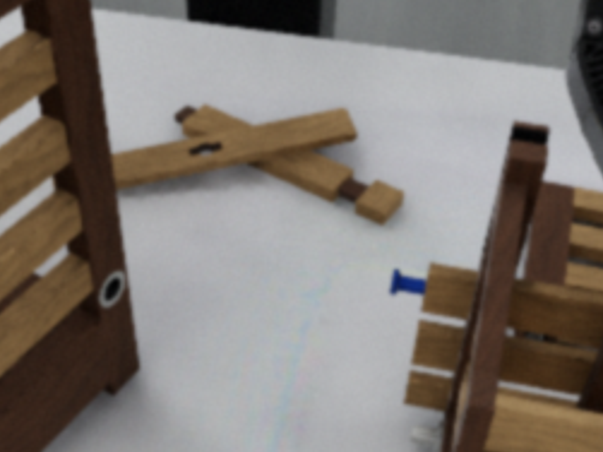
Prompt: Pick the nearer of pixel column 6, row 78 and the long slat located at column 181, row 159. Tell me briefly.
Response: It looks like pixel column 6, row 78 is nearer.

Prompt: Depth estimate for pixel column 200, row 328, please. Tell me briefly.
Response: It's about 47.1 cm away.

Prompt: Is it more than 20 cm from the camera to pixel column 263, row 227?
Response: Yep.

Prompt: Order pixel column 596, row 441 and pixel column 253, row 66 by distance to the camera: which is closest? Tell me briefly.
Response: Pixel column 596, row 441, it seems.

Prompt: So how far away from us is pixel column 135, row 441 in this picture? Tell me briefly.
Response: I'd say 42.2 cm.

